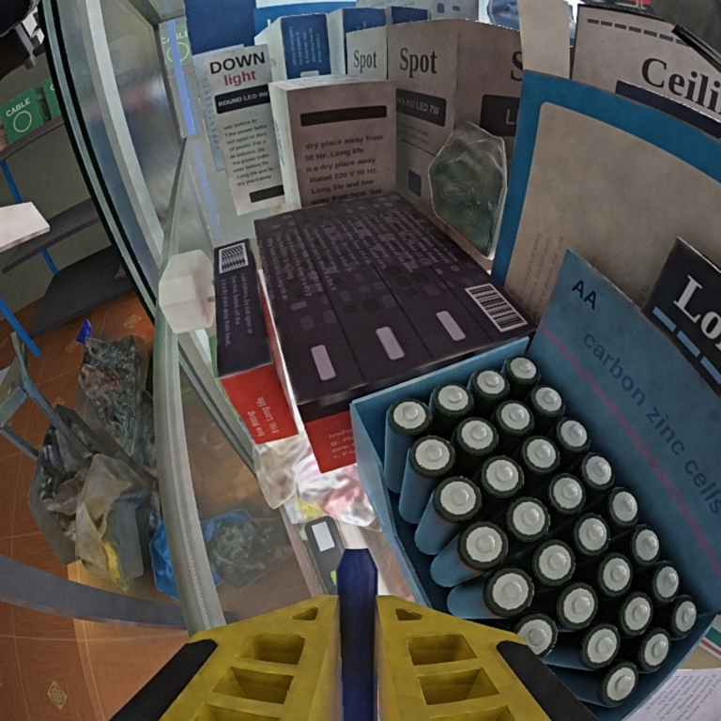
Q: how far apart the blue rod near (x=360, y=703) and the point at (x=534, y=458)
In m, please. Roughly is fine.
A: roughly 0.08 m
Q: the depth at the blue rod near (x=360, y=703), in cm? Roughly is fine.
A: roughly 6 cm
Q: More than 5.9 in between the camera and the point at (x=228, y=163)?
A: yes
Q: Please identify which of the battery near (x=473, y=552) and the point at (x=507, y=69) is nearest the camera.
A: the battery near (x=473, y=552)
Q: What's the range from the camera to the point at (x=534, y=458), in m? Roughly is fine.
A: roughly 0.09 m
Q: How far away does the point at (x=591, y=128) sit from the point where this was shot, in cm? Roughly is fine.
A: roughly 7 cm
